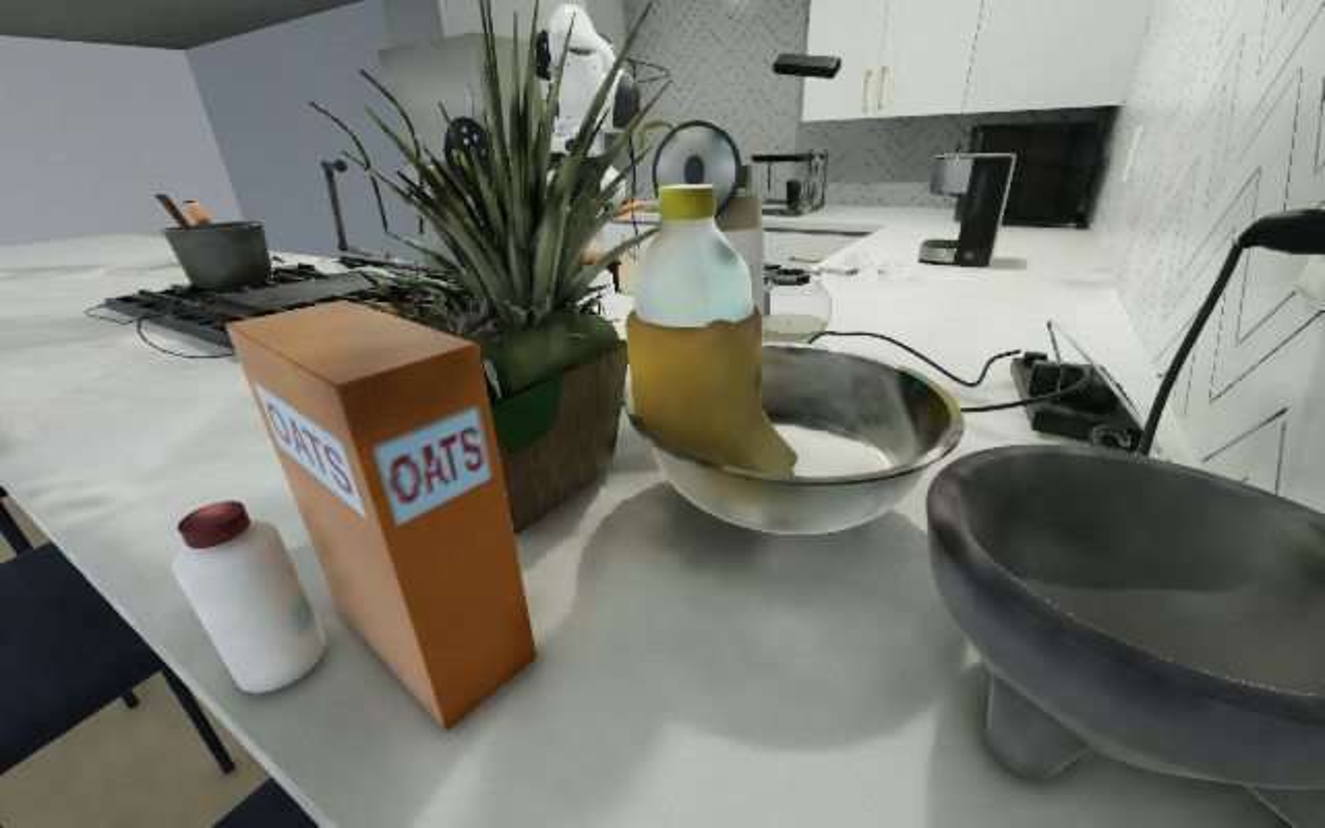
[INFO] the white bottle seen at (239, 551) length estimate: 12.1 cm
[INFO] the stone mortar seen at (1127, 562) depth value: 32.5 cm
